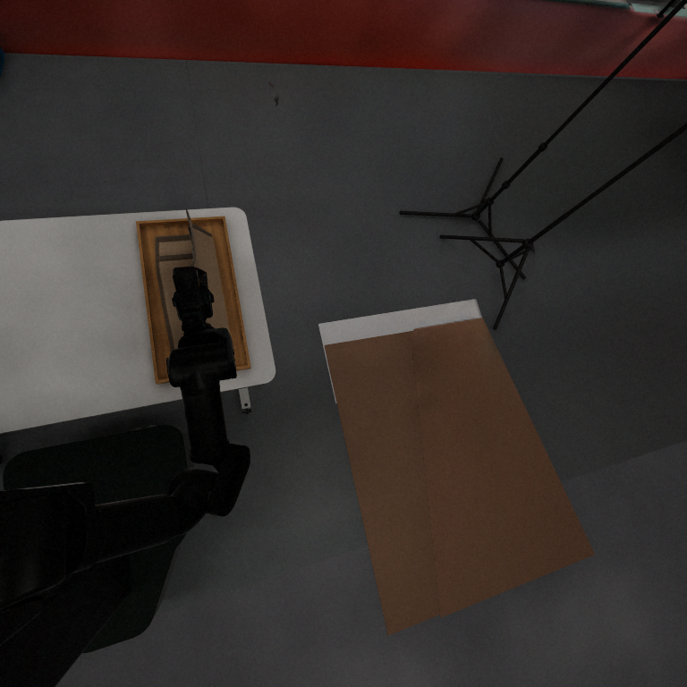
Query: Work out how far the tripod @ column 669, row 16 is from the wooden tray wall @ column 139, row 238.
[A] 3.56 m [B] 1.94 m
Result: B
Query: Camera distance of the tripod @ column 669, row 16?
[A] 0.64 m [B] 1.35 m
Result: B
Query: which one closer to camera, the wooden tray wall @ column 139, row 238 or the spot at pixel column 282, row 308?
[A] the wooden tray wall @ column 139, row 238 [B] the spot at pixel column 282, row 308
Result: A
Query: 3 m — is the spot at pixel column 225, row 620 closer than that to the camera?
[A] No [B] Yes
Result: B
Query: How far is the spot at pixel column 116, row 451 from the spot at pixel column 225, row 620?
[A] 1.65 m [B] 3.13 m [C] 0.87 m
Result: C
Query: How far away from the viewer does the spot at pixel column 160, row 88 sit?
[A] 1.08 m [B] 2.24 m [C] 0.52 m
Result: B
